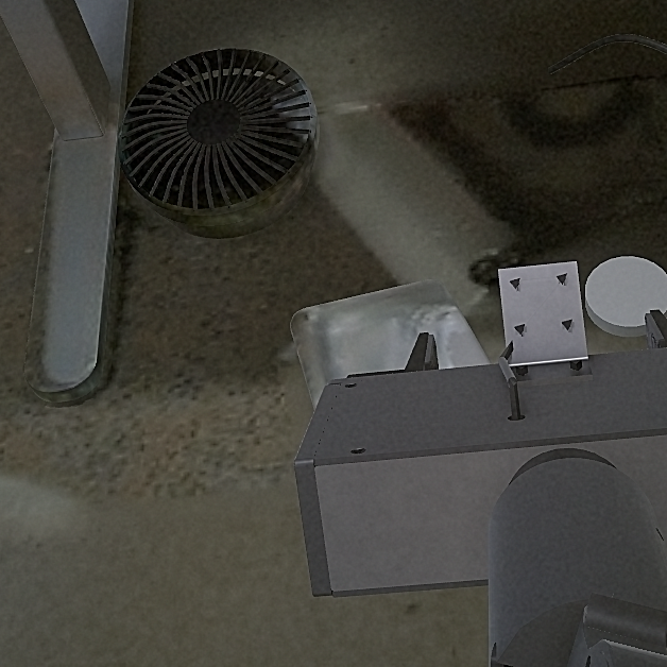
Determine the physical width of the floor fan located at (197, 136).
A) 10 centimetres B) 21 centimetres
B
